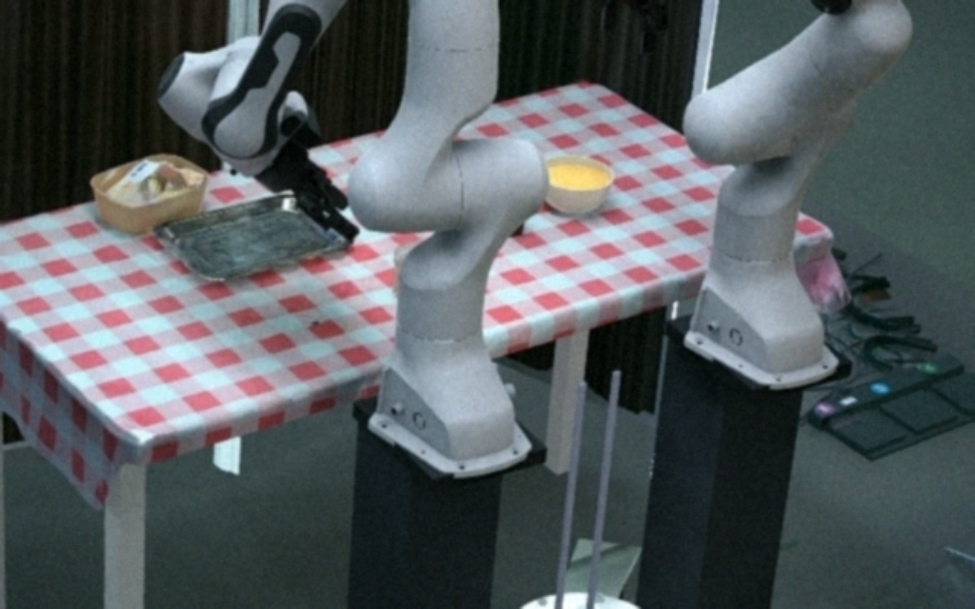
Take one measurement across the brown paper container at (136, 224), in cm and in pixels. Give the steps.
Real span ≈ 17.4 cm
Opposite edges: (97, 212), (209, 175)
Span in pixels = sqrt((209 - 97)^2 + (212 - 175)^2) = 118 px
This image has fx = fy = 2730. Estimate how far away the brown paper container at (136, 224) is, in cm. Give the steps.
Depth = focal length * real span / span in pixels = 2730 * 17.4 / 118 = 402.6 cm
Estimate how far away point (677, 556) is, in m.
3.93
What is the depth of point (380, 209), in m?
3.32
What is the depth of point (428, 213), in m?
3.34
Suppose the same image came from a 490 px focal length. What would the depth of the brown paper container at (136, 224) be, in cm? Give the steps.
Depth = focal length * real span / span in pixels = 490 * 17.4 / 118 = 72.3 cm
